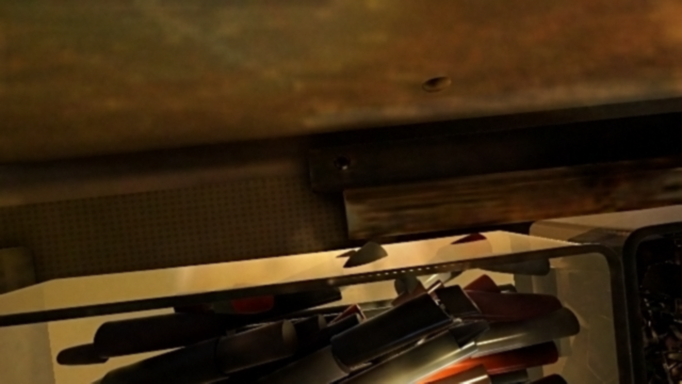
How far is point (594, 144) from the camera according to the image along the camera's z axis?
12.8 centimetres

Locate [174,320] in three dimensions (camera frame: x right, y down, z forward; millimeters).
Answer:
(-58, 45, 97)

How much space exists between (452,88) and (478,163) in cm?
5.1

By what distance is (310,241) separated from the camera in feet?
0.442

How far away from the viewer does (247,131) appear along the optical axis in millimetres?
115

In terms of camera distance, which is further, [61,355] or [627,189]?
[627,189]

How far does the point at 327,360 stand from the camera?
7.7 cm

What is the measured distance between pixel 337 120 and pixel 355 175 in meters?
0.026

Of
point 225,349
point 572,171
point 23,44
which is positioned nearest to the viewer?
point 23,44

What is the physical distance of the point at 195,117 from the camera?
0.089 meters

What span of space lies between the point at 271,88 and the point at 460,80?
54mm

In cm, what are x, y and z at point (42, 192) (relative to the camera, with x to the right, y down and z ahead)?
(-13.7, 0.0, 12.9)

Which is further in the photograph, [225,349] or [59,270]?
[59,270]

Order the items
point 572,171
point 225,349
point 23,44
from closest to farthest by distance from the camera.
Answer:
point 23,44 → point 225,349 → point 572,171

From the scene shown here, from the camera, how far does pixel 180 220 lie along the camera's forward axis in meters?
0.132

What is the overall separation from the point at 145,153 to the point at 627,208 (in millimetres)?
226

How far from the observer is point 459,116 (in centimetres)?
13.3

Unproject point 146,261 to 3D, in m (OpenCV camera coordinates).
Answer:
(-0.091, 0.033, 0.131)

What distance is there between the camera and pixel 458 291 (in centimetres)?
6.9

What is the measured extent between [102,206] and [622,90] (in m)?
0.232

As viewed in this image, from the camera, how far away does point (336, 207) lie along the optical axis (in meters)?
0.135

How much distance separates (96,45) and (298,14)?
3.3 cm

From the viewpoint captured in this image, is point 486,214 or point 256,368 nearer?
point 256,368
